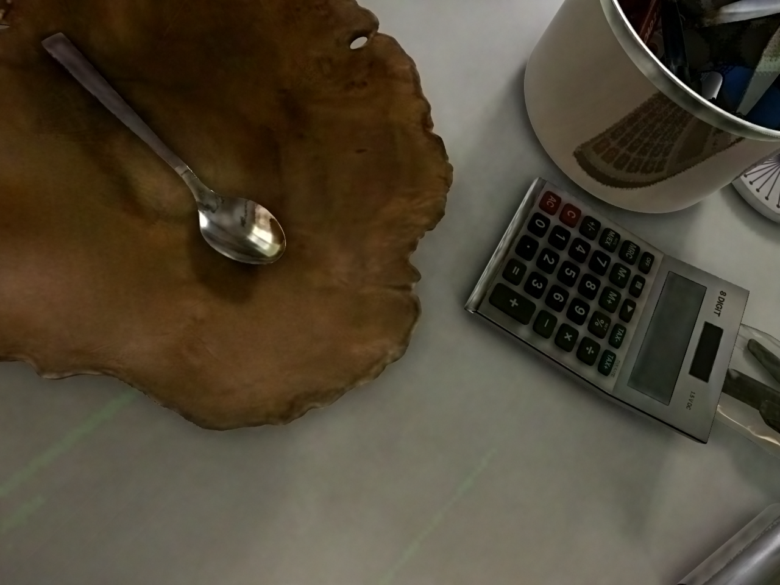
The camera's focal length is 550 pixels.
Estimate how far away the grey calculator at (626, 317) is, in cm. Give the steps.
True size ≈ 14.3 cm
Endpoints: (497, 246), (726, 372)
Apparent size = √((726 - 497)² + (372 - 246)²) = 261 px
Depth = focal length · true size / apparent size = 550 · 14.3 / 261 = 30.1 cm
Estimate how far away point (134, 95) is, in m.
0.284
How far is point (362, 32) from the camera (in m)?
0.288
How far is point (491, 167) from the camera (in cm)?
34.4
